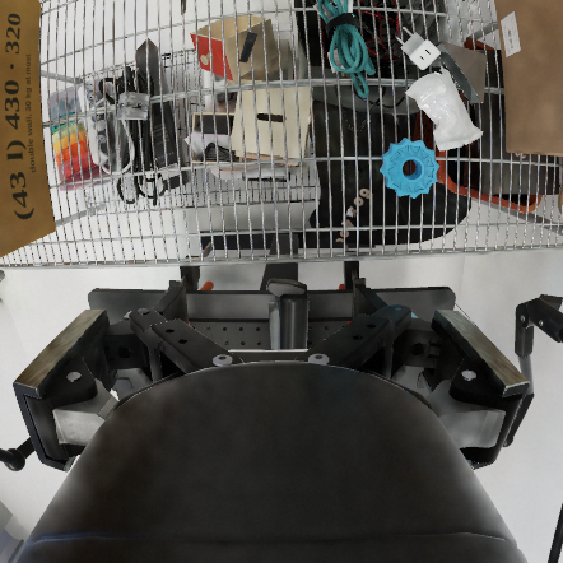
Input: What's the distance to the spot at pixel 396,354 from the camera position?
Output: 12.9 cm
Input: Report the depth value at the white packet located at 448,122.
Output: 39.9 cm
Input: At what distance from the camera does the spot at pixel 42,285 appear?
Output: 137.4 cm
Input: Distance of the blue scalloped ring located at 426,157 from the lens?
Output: 41.8 cm
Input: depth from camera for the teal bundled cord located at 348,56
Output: 37.6 cm
